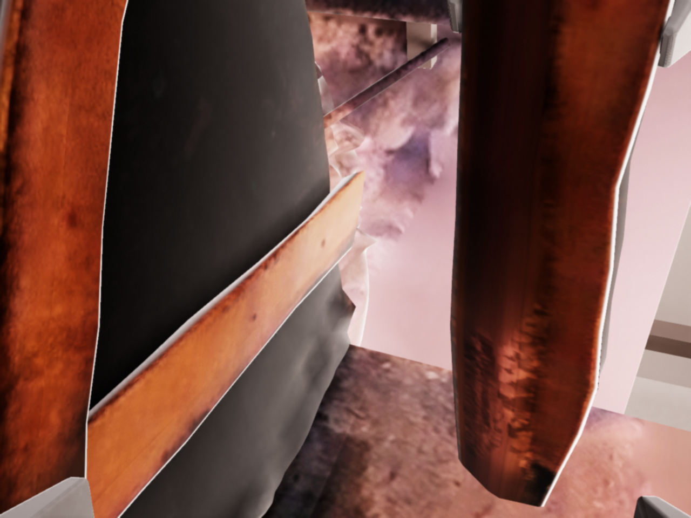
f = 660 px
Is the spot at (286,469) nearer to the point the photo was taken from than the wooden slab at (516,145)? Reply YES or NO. NO.
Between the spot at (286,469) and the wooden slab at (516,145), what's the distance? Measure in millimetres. 428 mm.
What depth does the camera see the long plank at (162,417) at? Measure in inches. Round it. 14 in.
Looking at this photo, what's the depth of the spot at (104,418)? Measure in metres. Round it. 0.31 m.
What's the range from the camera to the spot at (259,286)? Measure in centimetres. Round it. 43 cm.
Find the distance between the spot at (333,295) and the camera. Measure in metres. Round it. 0.62 m.
